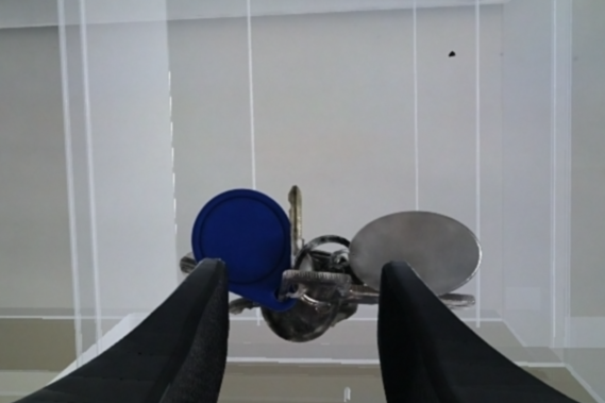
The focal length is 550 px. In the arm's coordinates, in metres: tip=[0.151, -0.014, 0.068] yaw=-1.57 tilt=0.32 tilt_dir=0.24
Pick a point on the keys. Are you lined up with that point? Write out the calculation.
Keys: at (238, 221)
Going straight down, the gripper lands at: (315, 244)
Gap right in the picture ≈ -0.024 m
Gap up in the picture ≈ 0.008 m
Picture right, in the arm's axes = (cos(yaw), sin(yaw)) = (cos(-1.57), sin(-1.57)) = (0.001, -1.000)
Picture up, in the arm's axes = (-sin(yaw), cos(yaw)) = (1.000, 0.001)
Move = gap right × picture right + gap up × picture up = -0.024 × (0.001, -1.000) + 0.008 × (1.000, 0.001) = (0.008, 0.024) m
Goal = tip + move = (0.151, -0.014) + (0.008, 0.024) = (0.159, 0.010) m
Distance to move = √(0.008² + 0.024²) = 0.025 m
Lined up (within 0.02 m)? 0.025 ≥ 0.02, so no
